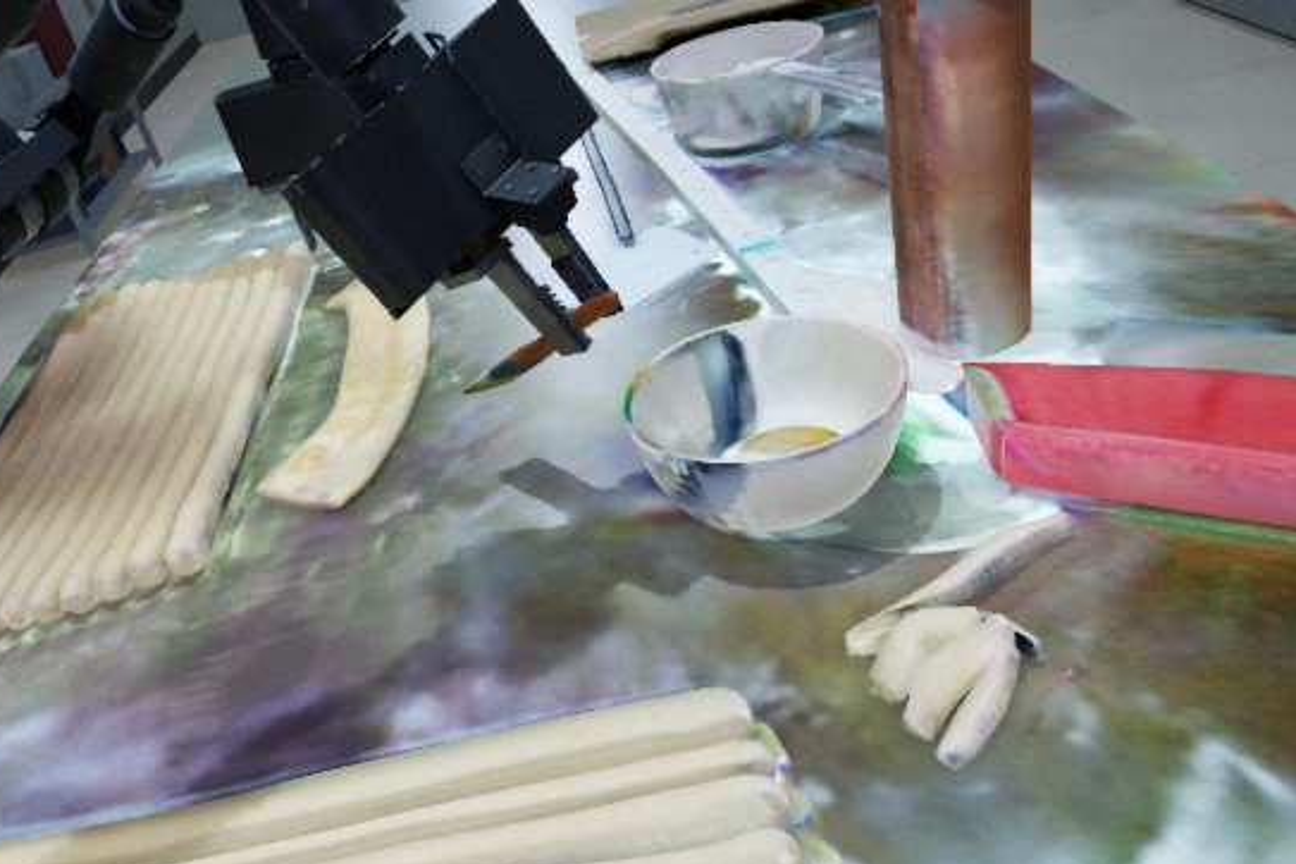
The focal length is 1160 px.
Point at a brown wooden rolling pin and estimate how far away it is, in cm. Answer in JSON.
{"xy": [970, 187], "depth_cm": 66.1}
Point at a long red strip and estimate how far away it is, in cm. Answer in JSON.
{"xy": [1199, 452], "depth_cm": 54.4}
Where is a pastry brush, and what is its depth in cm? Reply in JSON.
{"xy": [516, 359], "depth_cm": 64.3}
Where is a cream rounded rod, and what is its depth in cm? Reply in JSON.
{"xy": [712, 764], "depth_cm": 48.2}
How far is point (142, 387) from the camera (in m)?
0.96
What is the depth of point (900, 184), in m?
0.69
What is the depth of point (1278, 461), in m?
0.53
